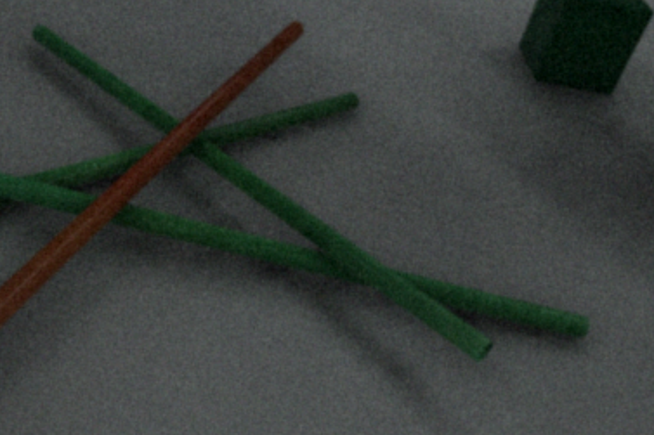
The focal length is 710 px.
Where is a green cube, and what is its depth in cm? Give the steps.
Pixel: (604, 11)
Endpoints: (532, 11), (632, 51)
Apparent size = sqrt((632 - 532)^2 + (51 - 11)^2) = 108 px
Actual size: about 6.4 cm
Distance from the camera = focal length * actual size / apparent size = 710 * 6.4 / 108 = 42.1 cm
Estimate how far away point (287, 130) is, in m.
0.319
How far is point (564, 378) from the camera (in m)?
0.235
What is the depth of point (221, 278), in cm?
23.9
